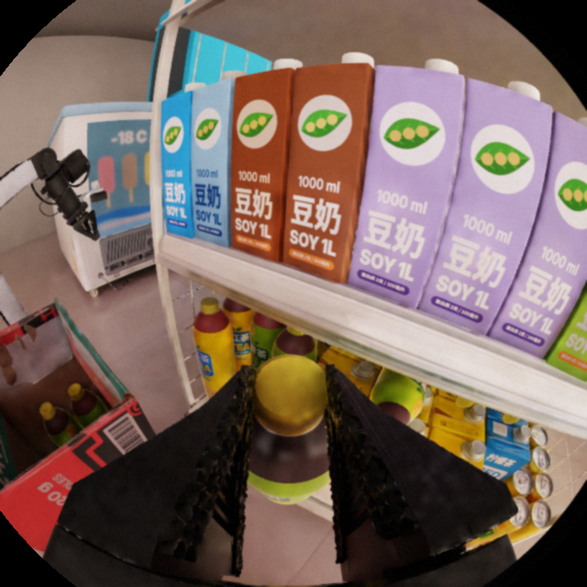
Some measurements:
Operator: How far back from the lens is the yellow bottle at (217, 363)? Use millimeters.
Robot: I'd estimate 423 mm.
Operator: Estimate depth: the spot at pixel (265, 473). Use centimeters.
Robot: Somewhere near 9.3 cm.
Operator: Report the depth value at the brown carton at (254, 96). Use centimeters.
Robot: 17.0 cm, roughly.
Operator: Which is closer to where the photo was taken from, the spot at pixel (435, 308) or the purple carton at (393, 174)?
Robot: The purple carton at (393, 174) is nearer.
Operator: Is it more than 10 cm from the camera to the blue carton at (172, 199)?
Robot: yes
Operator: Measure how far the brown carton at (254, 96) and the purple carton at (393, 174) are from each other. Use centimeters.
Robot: Roughly 13.7 cm.
